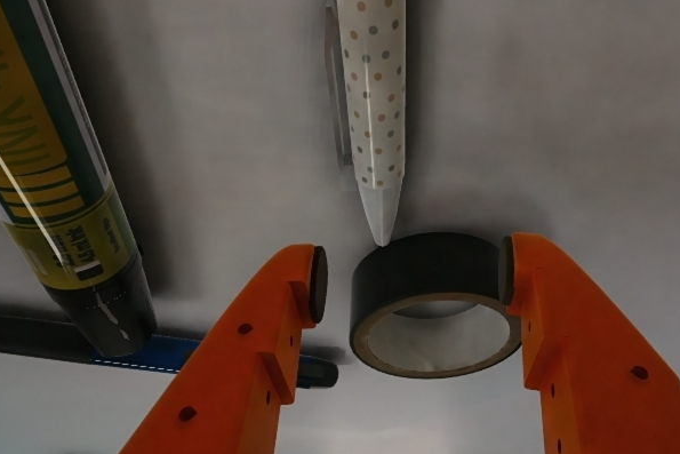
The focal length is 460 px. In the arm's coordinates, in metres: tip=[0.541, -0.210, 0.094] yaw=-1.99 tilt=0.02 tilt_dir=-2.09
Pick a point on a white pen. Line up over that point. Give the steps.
White pen: at (377, 18)
Spot straight below the gripper: (399, 146)
Offset right in the picture ≈ -0.004 m
Offset up in the picture ≈ 0.026 m
Picture right, in the arm's axes = (cos(yaw), sin(yaw)) = (cos(-1.99), sin(-1.99)) = (-0.407, -0.913)
Picture up, in the arm's axes = (-sin(yaw), cos(yaw)) = (0.913, -0.407)
Move = offset right × picture right + offset up × picture up = -0.004 × (-0.407, -0.913) + 0.026 × (0.913, -0.407) = (0.025, -0.007) m
New position = tip + move = (0.541, -0.210) + (0.025, -0.007) = (0.566, -0.217) m
Length of the move = √(0.025² + (-0.007)²) = 0.026 m
Lined up before the move (within 0.02 m)? 0.026 ≥ 0.02, so no
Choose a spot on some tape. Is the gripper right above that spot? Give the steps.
Tape: at (417, 343)
Spot straight below the gripper: (399, 146)
Offset right in the picture ≈ 0.006 m
Offset up in the picture ≈ -0.076 m
Picture right, in the arm's axes = (cos(yaw), sin(yaw)) = (cos(-1.99), sin(-1.99)) = (-0.407, -0.913)
Picture up, in the arm's axes = (-sin(yaw), cos(yaw)) = (0.913, -0.407)
Move = offset right × picture right + offset up × picture up = 0.006 × (-0.407, -0.913) + (-0.076) × (0.913, -0.407) = (-0.072, 0.025) m
New position = tip + move = (0.541, -0.210) + (-0.072, 0.025) = (0.469, -0.185) m
Length of the move = √((-0.072)² + 0.025²) = 0.076 m
Lined up (within 0.02 m)? 0.076 ≥ 0.02, so no
